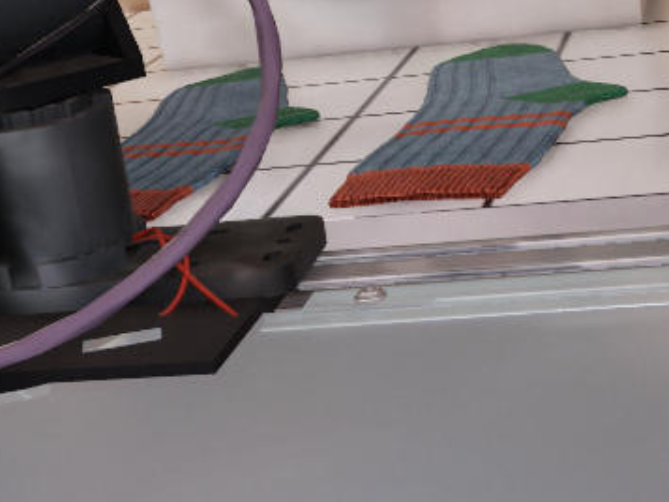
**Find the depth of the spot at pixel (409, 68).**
about 1.013 m

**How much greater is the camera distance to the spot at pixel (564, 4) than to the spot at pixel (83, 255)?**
about 0.429 m

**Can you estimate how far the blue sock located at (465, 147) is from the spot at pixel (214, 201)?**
about 0.247 m

